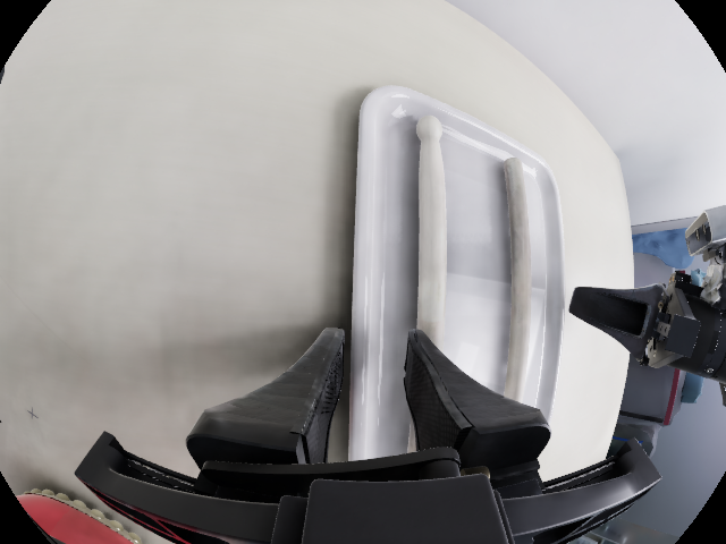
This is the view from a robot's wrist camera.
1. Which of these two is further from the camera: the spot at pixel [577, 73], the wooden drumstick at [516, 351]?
the spot at pixel [577, 73]
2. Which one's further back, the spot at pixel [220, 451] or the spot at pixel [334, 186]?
the spot at pixel [334, 186]
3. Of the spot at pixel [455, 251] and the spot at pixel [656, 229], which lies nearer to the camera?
the spot at pixel [455, 251]
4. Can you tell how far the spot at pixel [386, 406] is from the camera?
roughly 138mm
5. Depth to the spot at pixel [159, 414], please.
roughly 95mm
